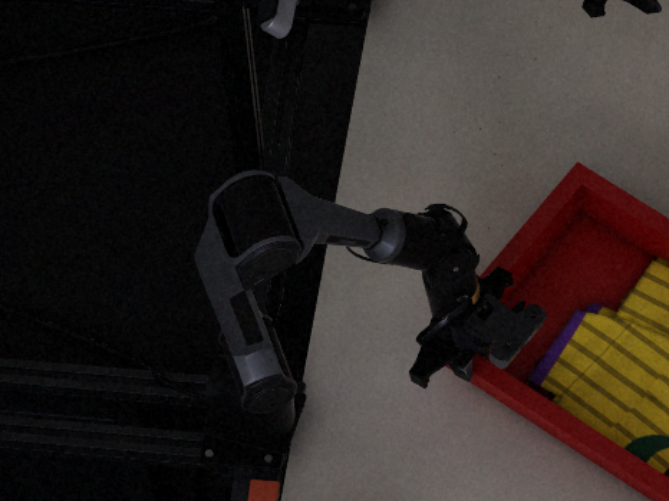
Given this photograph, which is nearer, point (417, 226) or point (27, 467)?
point (417, 226)

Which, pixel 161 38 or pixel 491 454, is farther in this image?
pixel 161 38

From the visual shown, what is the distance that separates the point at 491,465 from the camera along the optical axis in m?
4.46

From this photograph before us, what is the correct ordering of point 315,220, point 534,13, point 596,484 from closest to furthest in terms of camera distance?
point 315,220, point 596,484, point 534,13

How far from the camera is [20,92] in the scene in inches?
186.35

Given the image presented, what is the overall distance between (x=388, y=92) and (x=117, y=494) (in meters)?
0.62

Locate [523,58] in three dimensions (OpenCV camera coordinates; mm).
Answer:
(221, -225, 4721)

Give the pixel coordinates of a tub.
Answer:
(573,256)

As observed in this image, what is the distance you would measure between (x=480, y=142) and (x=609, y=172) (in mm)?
155

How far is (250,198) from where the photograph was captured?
13.447 ft

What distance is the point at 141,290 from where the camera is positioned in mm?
4593

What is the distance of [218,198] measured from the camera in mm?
4138

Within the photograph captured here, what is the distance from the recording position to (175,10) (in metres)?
4.78

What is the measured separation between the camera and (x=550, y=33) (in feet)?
15.54

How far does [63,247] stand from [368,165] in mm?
363

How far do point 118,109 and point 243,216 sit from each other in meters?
0.66

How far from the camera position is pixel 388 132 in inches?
184.15

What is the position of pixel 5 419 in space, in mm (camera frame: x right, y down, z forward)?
(-366, 188, 4490)
